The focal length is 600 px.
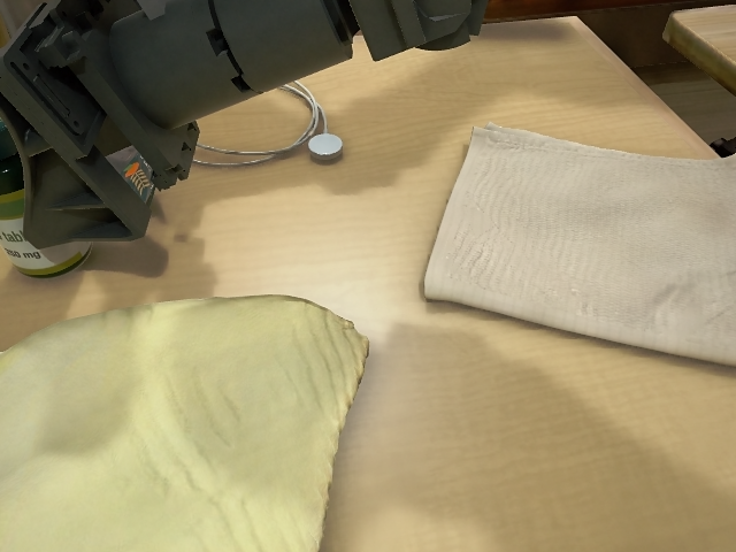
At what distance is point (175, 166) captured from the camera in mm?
309

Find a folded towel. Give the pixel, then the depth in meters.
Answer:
(615, 230), 0.398 meters

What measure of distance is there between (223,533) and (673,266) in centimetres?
30.5

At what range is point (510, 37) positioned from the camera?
2.033 ft

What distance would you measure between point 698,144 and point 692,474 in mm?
304

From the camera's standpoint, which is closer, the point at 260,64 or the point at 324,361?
the point at 260,64

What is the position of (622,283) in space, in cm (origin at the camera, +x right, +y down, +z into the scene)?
(15.7, 0.5, 36.8)

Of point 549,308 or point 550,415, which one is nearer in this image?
point 550,415

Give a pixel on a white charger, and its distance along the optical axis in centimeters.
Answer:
[319, 147], 47.4 centimeters

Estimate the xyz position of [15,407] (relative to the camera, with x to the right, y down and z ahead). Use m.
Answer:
(-0.151, 0.056, 0.256)

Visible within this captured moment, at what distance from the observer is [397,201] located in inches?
17.29

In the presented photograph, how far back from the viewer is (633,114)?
0.520m

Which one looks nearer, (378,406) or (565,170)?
(378,406)

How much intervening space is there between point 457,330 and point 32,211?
0.244 m

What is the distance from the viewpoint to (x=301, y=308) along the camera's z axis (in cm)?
31.0

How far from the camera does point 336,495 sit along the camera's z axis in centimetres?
28.9

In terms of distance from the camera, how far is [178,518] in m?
0.237

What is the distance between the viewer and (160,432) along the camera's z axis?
257 mm

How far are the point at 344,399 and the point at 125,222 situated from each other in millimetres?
142
